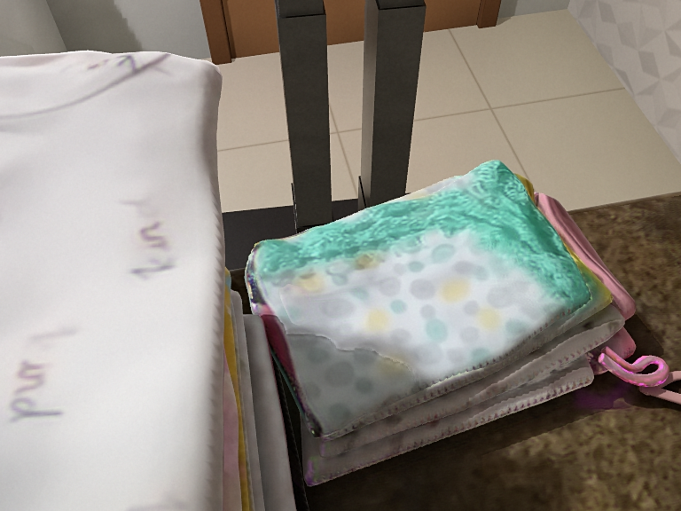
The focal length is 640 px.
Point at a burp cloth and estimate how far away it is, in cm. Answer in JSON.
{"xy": [478, 286], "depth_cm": 31.9}
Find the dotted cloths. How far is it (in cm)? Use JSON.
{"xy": [316, 467], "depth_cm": 28.9}
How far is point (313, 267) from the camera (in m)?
0.324
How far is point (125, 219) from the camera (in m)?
0.163
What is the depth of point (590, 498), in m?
0.303
